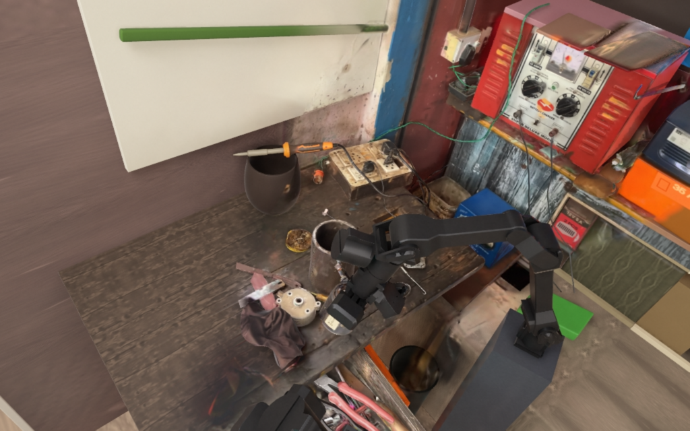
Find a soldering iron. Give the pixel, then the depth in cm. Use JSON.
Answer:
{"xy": [292, 150], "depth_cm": 126.6}

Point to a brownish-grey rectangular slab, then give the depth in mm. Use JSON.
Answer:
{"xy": [637, 56], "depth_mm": 1184}

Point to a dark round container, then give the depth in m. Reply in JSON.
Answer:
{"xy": [273, 194], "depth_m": 1.249}

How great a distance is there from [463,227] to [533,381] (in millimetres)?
520

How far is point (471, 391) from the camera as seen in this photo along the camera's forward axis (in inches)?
49.89

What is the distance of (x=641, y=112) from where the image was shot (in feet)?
4.470

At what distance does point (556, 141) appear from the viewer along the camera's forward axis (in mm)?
1421

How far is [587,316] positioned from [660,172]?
0.509m

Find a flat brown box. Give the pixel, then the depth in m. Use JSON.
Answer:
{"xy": [564, 27], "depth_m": 1.263}

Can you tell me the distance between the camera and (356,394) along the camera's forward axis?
3.482 feet

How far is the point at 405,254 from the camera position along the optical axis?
81.0 centimetres

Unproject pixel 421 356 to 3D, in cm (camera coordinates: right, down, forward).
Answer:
(26.6, 49.1, 166.9)

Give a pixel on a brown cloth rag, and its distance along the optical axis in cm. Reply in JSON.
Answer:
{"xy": [265, 327], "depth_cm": 100.8}

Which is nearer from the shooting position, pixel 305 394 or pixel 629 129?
pixel 305 394

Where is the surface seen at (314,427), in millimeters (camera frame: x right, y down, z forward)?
(-31, 216, 487)

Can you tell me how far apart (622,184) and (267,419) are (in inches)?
50.58

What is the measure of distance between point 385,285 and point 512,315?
1.532 feet

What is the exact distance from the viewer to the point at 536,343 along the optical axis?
109.3 centimetres

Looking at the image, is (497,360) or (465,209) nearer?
(497,360)

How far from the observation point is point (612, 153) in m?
1.416

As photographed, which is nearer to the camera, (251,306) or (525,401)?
(251,306)

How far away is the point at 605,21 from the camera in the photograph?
1.344 metres
